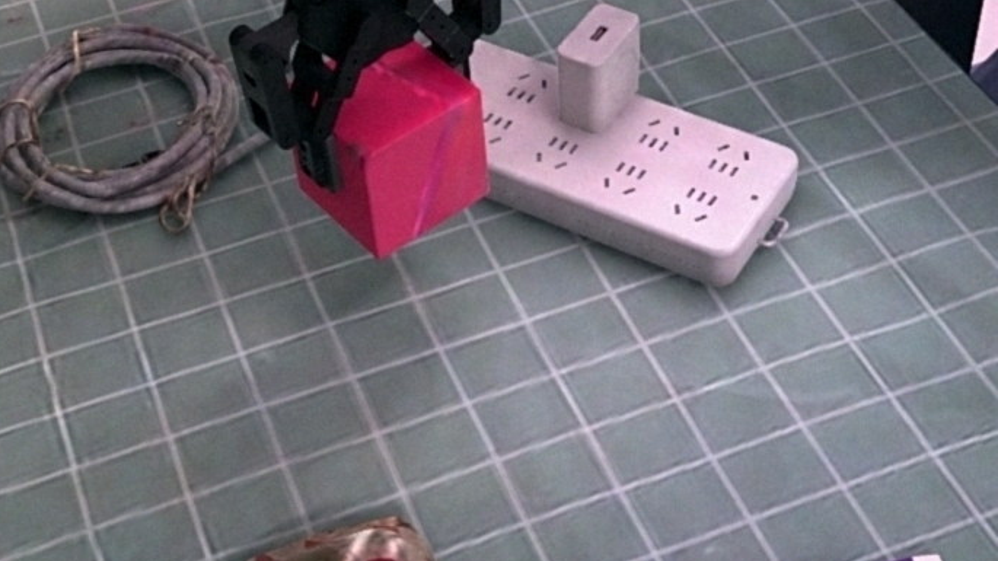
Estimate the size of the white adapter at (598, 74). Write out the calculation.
Real span ~ 7.2 cm
Edges: (598, 4), (598, 134)
Span in pixels = 134 - 4 = 130 px
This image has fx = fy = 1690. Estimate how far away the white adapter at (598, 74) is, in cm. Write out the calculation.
Distance from the camera = focal length * real span / span in pixels = 1690 * 7.2 / 130 = 93.6 cm
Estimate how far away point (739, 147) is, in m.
0.93
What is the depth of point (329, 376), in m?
0.87
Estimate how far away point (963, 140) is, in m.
0.96
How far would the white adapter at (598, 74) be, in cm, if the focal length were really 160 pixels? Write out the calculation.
Distance from the camera = focal length * real span / span in pixels = 160 * 7.2 / 130 = 8.9 cm
